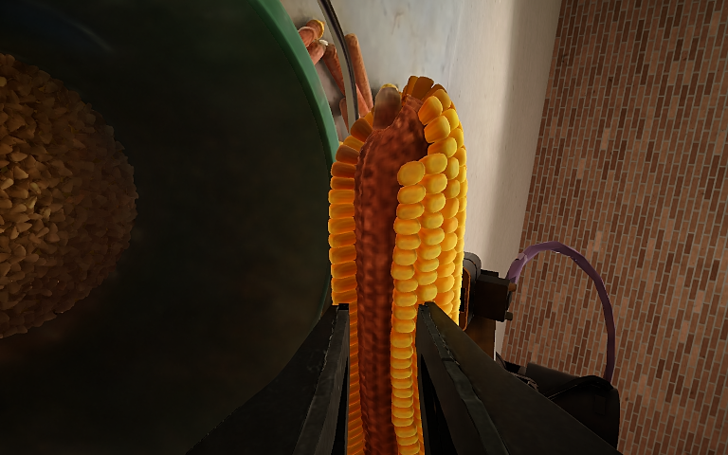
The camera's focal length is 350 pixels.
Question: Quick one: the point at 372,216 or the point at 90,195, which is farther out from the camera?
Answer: Looks like the point at 90,195.

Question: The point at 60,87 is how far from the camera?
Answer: 29.4 cm or so.

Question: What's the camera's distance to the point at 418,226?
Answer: The point at 418,226 sits about 10.3 cm away.

